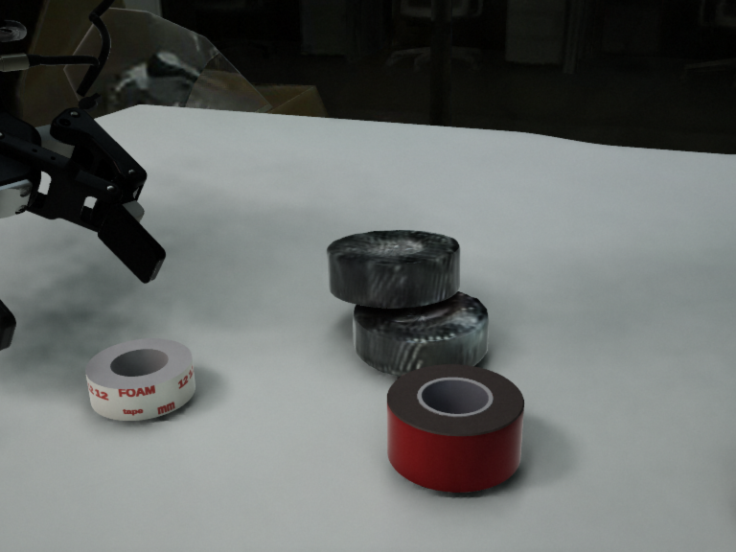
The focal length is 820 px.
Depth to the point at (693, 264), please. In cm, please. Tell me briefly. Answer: The camera depth at the point at (693, 264) is 50.6 cm.
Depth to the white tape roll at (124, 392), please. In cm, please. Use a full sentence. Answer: The camera depth at the white tape roll at (124, 392) is 34.3 cm.
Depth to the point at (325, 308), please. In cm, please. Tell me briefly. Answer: The camera depth at the point at (325, 308) is 45.5 cm.
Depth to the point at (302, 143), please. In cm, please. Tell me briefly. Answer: The camera depth at the point at (302, 143) is 80.1 cm.
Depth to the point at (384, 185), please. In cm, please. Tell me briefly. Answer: The camera depth at the point at (384, 185) is 66.8 cm.
